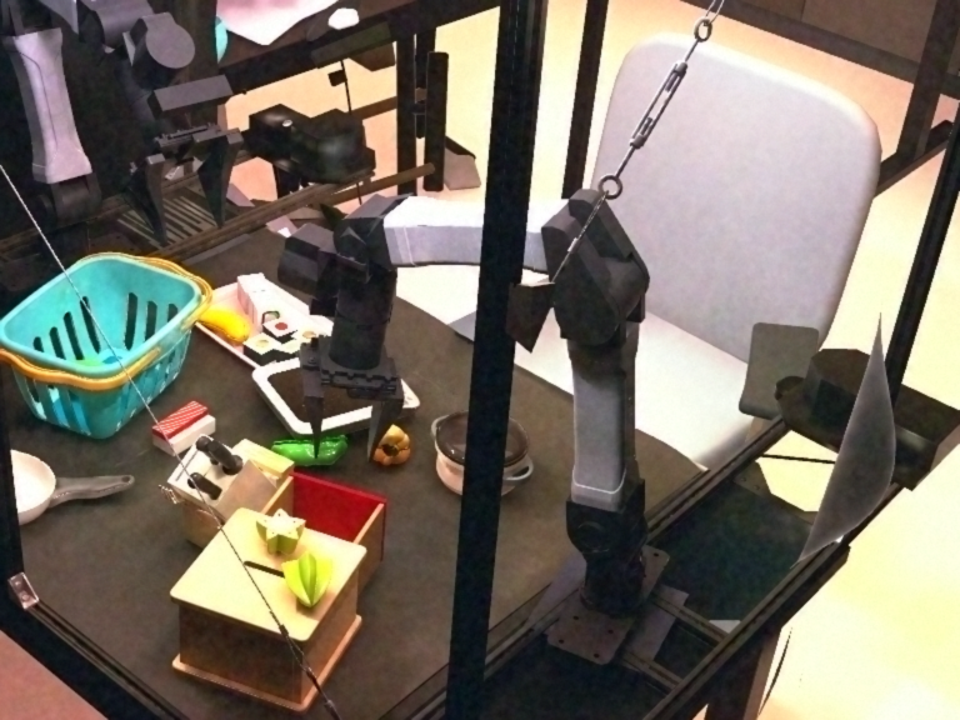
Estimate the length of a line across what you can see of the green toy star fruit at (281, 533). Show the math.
Actual size: about 4.8 cm
Edges: (256, 521), (297, 542)
Apparent size = sqrt((297 - 256)^2 + (542 - 521)^2) = 46 px
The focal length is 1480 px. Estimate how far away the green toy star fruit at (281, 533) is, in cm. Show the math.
Distance from the camera = focal length * actual size / apparent size = 1480 * 4.8 / 46 = 154.4 cm
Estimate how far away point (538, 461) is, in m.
1.851
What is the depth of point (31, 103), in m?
1.930
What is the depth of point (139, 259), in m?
1.926
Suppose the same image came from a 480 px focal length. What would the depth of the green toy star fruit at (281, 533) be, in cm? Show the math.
Distance from the camera = focal length * actual size / apparent size = 480 * 4.8 / 46 = 50.1 cm
